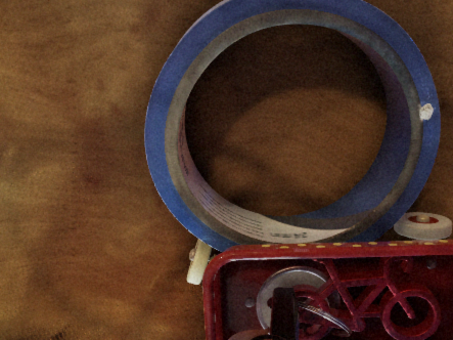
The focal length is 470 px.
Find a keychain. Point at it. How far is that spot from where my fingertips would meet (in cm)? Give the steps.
Where the fingertips would meet: pixel (374, 306), depth ~ 16.7 cm
Keychain: pixel (324, 314), depth ~ 15.5 cm
Ahead = object depth - fingertip depth = 15.5 - 16.7 = -1.2 cm
Right of the fingertips ~ -1.9 cm
Down from the fingertips ~ 0.0 cm
Straight-line distance = sqrt(ahead**2 + right**2 + down**2) = sqrt((-1.2)**2 + (-1.9)**2 + 0.0**2) = 2.2 cm
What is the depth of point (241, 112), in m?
0.18
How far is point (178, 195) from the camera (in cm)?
15.7
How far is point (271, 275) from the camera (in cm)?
16.5
